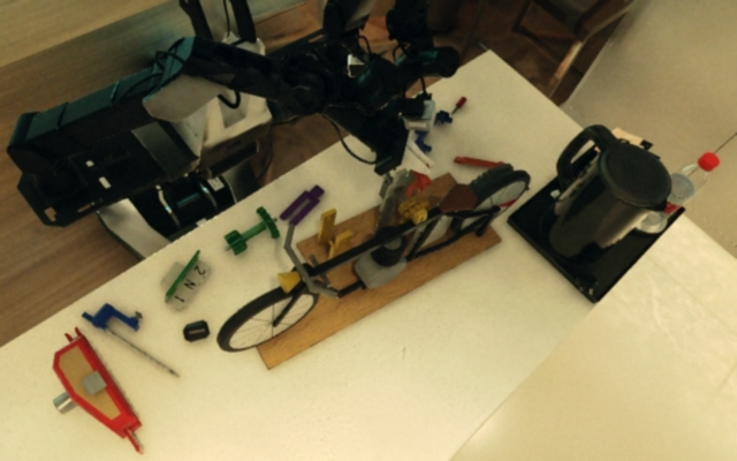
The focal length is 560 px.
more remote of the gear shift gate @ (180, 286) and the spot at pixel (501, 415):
the spot at pixel (501, 415)
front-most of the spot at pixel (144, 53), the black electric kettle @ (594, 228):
the black electric kettle @ (594, 228)
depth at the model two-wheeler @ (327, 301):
1.0 m
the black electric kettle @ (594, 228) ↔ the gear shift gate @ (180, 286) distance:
0.7 m
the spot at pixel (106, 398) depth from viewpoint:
0.8 m
